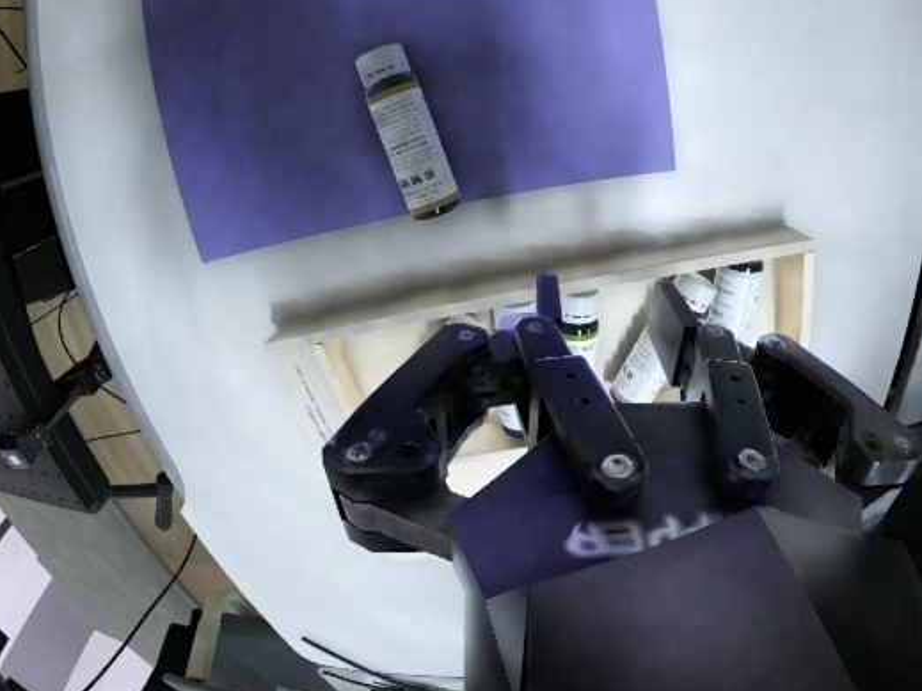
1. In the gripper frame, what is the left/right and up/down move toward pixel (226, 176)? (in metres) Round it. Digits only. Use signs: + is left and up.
[0.19, 0.04]
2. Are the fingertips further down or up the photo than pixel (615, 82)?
Down
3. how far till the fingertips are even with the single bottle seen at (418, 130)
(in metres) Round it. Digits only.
0.04
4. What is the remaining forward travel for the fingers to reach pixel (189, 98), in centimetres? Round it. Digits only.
6
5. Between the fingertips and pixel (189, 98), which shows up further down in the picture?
The fingertips
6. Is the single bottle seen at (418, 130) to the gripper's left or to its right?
left
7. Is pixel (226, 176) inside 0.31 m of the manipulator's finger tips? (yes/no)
Yes
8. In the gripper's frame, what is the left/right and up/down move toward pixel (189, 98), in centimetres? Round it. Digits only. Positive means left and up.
[21, 9]
